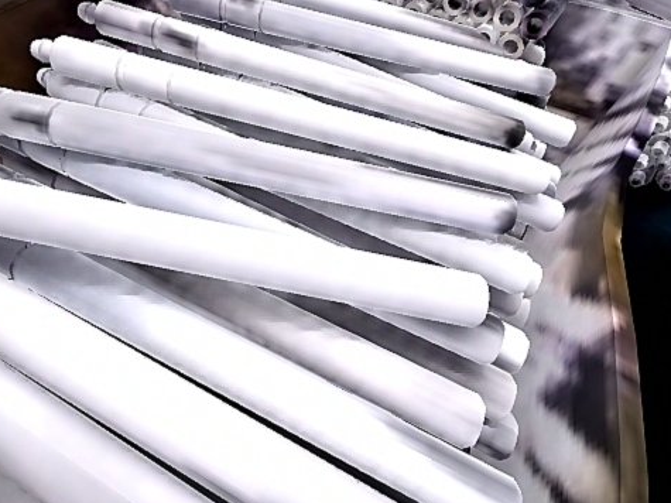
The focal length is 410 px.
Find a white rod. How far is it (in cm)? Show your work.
Position in the image: (452, 208)
Edges: (200, 175), (209, 131)
Span in the image = sqrt((209 - 200)^2 + (175 - 131)^2) = 45 px
Real span: about 1.0 cm
Depth = focal length * real span / span in the image = 410 * 1.0 / 45 = 9.1 cm
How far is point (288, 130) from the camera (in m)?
0.118
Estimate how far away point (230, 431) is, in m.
0.062
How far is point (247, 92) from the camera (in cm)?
11.5
